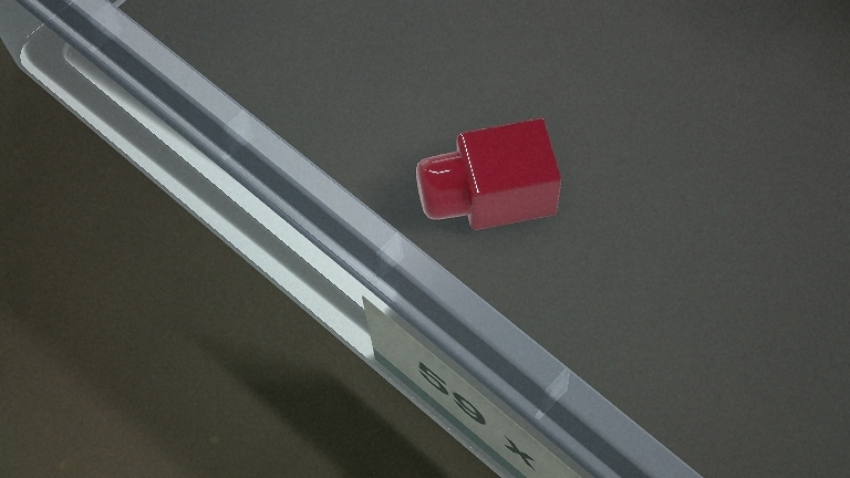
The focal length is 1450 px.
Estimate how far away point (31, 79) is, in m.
0.67
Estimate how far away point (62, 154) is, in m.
0.65
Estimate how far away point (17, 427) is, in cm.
59.6
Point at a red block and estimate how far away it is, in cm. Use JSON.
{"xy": [485, 183], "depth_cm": 60.1}
